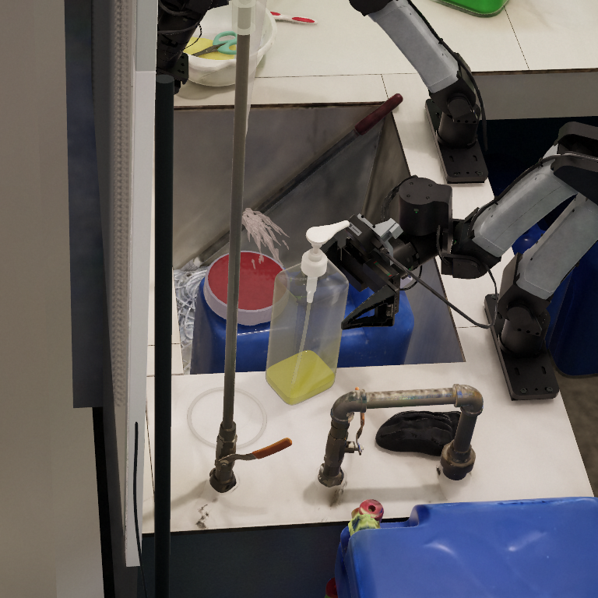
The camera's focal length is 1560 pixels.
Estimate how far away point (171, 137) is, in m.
1.682
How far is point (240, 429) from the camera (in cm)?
216.8
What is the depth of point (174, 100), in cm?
263.9
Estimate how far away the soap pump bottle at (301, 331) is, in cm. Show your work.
Actual size ≈ 10.0 cm
Opposite edges: (270, 328), (341, 335)
Apparent size = √((341 - 270)² + (335 - 328)²) = 71 px
Depth = focal length · actual size / apparent size = 1560 · 10.0 / 71 = 219.7 cm
